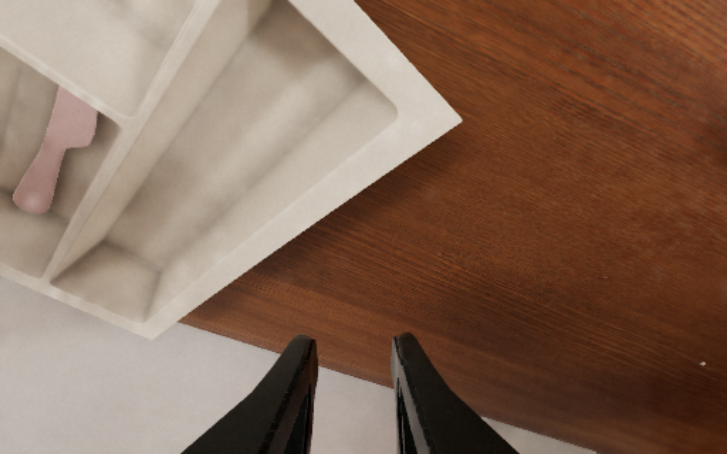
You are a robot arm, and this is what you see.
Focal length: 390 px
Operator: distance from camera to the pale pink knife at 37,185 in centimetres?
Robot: The pale pink knife at 37,185 is at a depth of 27.2 cm.
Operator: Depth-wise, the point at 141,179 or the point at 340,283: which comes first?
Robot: In the comparison between the point at 141,179 and the point at 340,283, the closer to the camera is the point at 141,179.
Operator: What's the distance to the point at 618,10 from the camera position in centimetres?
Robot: The distance from the camera to the point at 618,10 is 16.1 cm.
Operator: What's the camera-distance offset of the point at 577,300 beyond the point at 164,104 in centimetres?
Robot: The depth offset of the point at 577,300 relative to the point at 164,104 is 13.3 cm.
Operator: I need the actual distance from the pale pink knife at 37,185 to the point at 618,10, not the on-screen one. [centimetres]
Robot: The pale pink knife at 37,185 and the point at 618,10 sit about 35.6 cm from each other.
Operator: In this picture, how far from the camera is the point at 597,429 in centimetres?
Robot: The range from the camera to the point at 597,429 is 48.9 cm.
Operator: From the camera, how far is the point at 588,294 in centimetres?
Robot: Measured from the camera, the point at 588,294 is 29.8 cm away.
